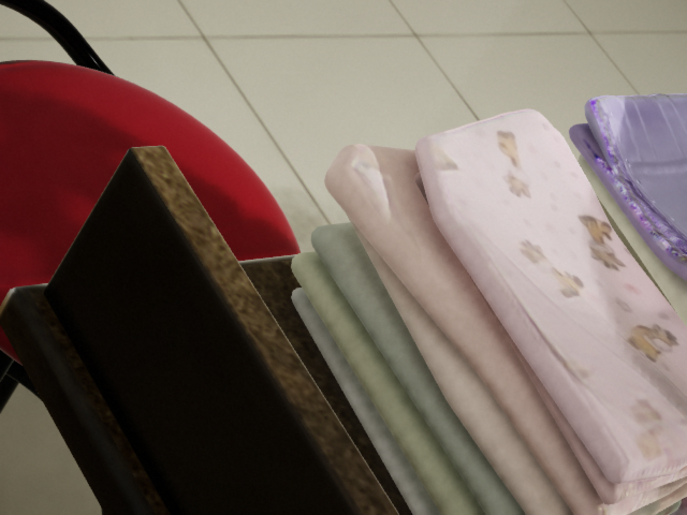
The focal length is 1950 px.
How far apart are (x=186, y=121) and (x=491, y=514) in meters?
0.787

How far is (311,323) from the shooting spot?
105.1cm

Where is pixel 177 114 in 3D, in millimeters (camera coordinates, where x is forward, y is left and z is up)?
(1679, 143, 123)

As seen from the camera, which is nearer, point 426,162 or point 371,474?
point 371,474

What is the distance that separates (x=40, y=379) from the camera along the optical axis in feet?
3.156

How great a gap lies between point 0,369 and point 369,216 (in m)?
0.599

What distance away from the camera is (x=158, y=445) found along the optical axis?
918 mm

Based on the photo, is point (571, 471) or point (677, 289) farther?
point (677, 289)

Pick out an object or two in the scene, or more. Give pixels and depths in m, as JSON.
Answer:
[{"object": "pink blanket", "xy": [607, 336], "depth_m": 0.974}]

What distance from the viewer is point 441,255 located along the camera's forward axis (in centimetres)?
98.1

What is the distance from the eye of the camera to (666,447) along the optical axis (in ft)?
3.066

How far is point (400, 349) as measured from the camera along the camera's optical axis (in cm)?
99.6

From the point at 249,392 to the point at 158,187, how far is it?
10.9 cm

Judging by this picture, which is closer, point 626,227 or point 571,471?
point 571,471

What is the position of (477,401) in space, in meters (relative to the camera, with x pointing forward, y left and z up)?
(0.962, -0.066, -0.071)

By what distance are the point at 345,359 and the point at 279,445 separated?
186mm

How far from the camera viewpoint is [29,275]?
1461 mm

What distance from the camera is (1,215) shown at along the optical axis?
4.860ft
